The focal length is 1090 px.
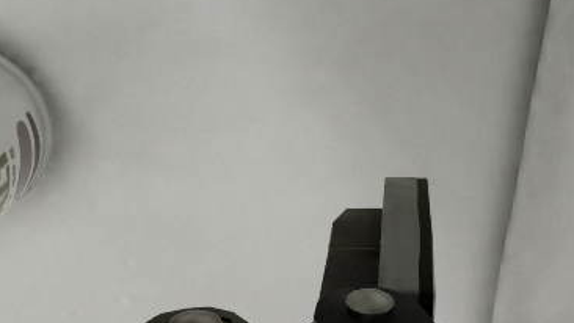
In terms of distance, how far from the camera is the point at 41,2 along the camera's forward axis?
0.263 meters

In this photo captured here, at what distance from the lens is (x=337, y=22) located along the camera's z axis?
0.848ft

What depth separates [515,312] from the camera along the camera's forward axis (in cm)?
27.4

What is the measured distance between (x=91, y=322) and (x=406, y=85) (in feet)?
0.346

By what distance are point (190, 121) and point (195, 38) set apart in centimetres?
2.1

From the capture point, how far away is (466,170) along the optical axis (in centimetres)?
26.9

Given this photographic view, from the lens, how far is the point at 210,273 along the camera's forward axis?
28.5cm

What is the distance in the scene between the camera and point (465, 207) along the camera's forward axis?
273 mm

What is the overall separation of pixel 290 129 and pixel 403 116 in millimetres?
28

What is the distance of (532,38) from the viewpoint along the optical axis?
25.6 centimetres

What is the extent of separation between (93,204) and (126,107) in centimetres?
2.8

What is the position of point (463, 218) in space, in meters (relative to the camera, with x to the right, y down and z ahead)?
(0.045, 0.015, 0.274)

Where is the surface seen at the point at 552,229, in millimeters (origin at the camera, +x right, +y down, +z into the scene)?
(66, 17, 265)

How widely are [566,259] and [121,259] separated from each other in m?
0.114

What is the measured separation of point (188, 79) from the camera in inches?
10.50

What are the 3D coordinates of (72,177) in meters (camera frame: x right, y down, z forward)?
(-0.054, 0.004, 0.279)

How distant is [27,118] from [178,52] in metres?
0.038

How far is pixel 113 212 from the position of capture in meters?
0.281
